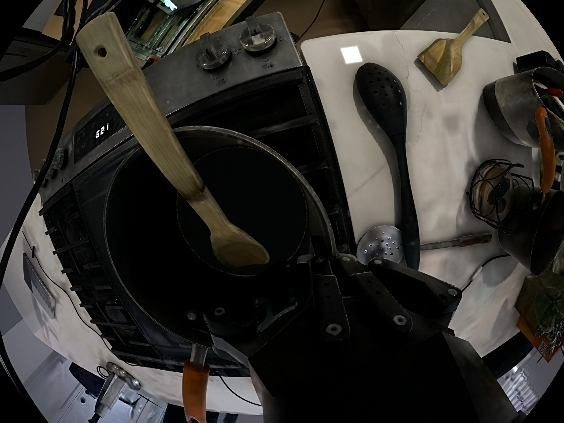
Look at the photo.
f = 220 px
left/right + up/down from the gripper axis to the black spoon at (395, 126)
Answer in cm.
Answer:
Right: 12.2 centimeters, up: 11.2 centimeters
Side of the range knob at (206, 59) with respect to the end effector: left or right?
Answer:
Left
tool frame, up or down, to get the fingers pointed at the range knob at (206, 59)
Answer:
Up
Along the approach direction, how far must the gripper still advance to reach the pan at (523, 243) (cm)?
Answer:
2.4 centimeters
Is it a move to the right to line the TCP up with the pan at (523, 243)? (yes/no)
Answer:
Yes
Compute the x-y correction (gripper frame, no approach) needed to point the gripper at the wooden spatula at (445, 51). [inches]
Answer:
Right: 9.4 inches, up: 10.3 inches
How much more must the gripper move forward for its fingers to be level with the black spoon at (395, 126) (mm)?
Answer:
107 millimeters
